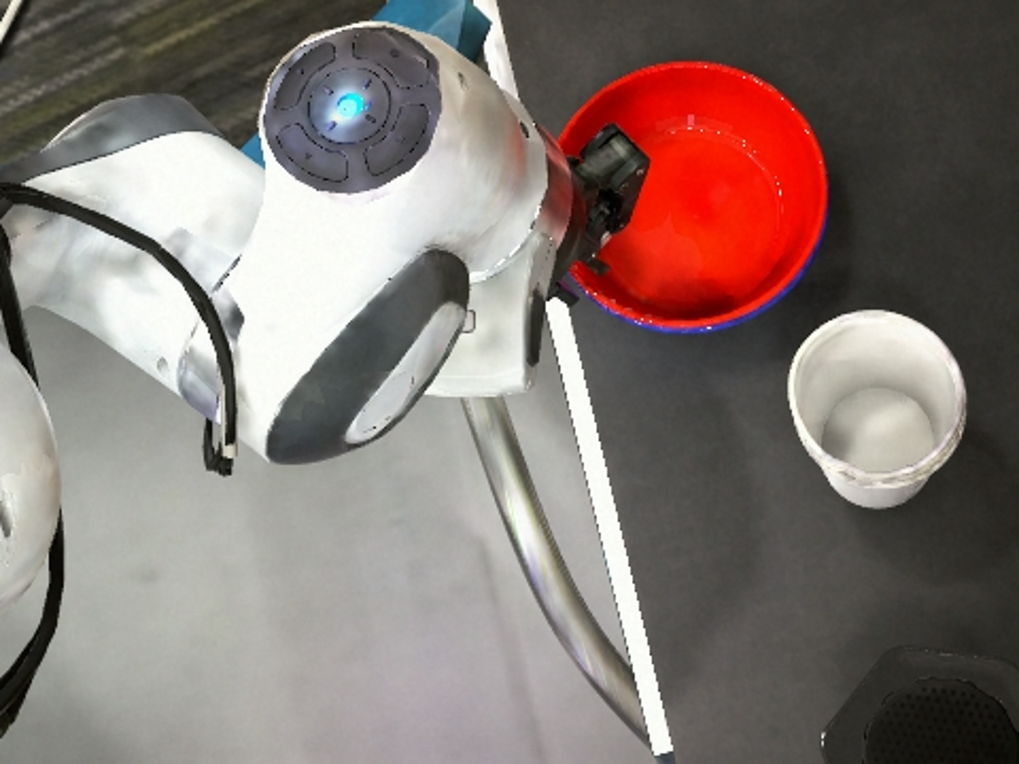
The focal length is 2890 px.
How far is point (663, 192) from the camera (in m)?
1.485
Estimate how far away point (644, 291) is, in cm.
147.3
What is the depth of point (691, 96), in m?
1.478
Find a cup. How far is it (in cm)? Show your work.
Location: (850, 385)
Endpoints: (814, 331), (938, 455)
Size in the image = √((938 - 814)² + (455 - 331)²) = 175 px
True size ≈ 8.1 cm
Depth = focal length × true size / size in the image = 2890 × 8.1 / 175 = 133.8 cm
